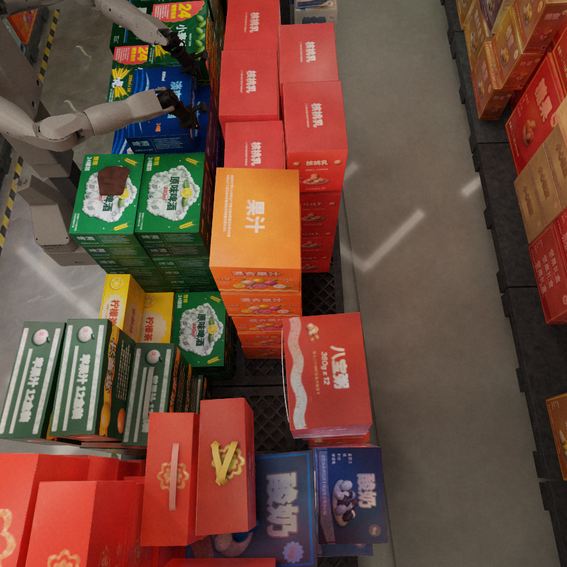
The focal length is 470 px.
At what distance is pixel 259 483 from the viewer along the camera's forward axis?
1.755 meters

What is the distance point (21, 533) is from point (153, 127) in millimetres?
1572

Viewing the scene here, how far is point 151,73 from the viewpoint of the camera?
2182 mm

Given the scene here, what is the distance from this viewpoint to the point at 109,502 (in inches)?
48.09

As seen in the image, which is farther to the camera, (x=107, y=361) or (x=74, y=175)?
(x=74, y=175)

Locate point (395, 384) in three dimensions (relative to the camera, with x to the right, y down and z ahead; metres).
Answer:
(0.670, 0.602, 2.822)

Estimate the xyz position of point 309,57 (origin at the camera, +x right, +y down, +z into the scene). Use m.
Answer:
(0.116, -0.992, 2.063)

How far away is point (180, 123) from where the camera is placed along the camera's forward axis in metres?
1.989

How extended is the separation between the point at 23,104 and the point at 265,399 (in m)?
1.849

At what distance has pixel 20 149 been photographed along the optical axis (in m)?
2.258

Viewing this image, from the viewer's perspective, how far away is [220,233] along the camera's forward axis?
64.56 inches

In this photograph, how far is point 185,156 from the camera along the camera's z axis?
2.132 meters

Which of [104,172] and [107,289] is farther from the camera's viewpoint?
[107,289]

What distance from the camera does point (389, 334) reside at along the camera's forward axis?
293.9 cm

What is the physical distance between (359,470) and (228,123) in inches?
58.36

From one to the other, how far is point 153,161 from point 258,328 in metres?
0.896

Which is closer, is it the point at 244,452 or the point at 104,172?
the point at 244,452
